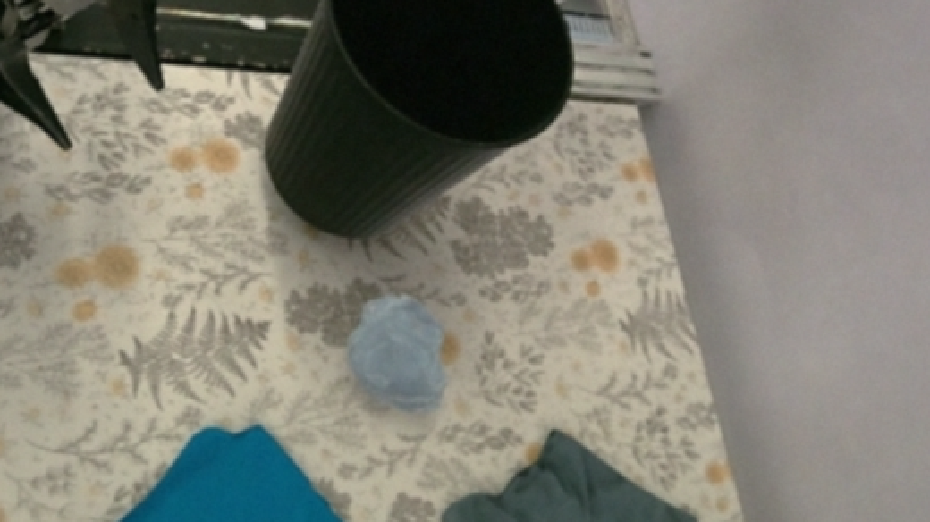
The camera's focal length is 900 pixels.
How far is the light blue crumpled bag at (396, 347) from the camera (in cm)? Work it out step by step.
Actual size: about 11.8 cm
Edges: (393, 297), (400, 409)
Size in pixels = sqrt((400 - 393)^2 + (409 - 297)^2) = 112 px
Depth = focal length * actual size / size in pixels = 900 * 11.8 / 112 = 94.8 cm
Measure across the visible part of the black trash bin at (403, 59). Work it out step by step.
Actual size: about 22.0 cm
Edges: (304, 44), (541, 133)
Size in pixels = sqrt((541 - 304)^2 + (133 - 44)^2) = 253 px
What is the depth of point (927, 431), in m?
0.952
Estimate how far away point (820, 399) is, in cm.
107.0
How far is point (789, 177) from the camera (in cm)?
110.6
